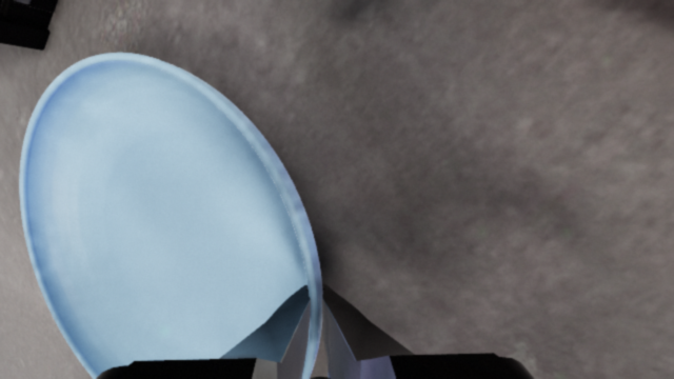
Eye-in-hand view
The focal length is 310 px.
1. Answer this for the image: the surface at (x=319, y=190) closer to the camera than the surface at (x=159, y=278)? Write 1 for yes and 0 for no.
1
2. Quick one: depth of the surface at (x=345, y=235)?
about 0.151 meters
3. How far does the camera sit from the surface at (x=408, y=319)?
about 0.148 meters
4. Does the surface at (x=276, y=378) or the surface at (x=235, y=165) sit farther from the camera?
the surface at (x=235, y=165)
5. Length of the straight line joining the surface at (x=235, y=165) and the surface at (x=408, y=319)?
about 0.111 meters
6. distance from camera to the surface at (x=579, y=77)?
about 0.105 meters
